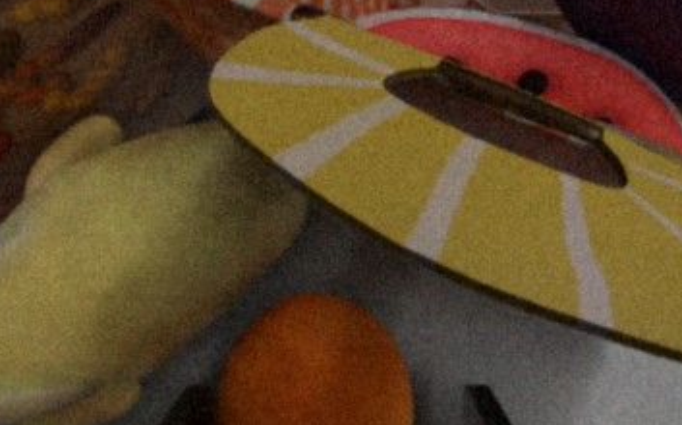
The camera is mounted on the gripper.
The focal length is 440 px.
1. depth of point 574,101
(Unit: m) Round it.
0.12
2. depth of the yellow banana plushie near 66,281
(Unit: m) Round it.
0.10
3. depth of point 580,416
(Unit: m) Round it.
0.14
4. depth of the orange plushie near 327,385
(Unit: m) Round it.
0.11
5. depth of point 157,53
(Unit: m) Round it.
0.16
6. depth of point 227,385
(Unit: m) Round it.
0.11
